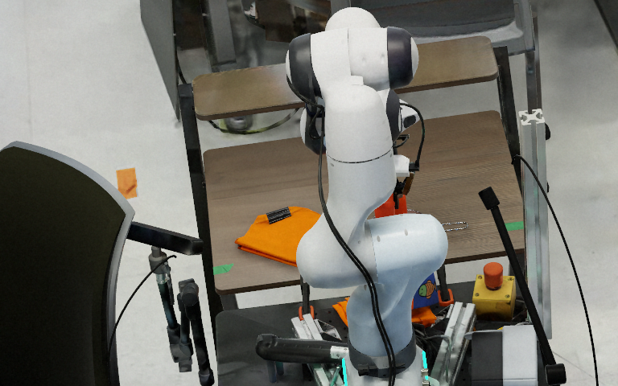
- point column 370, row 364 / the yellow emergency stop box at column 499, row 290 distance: 0.42 metres
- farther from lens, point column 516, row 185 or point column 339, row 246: point column 516, row 185
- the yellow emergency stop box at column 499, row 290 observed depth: 4.17 metres
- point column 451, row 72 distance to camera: 4.60 metres
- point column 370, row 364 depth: 3.86 metres
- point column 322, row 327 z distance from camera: 4.18 metres
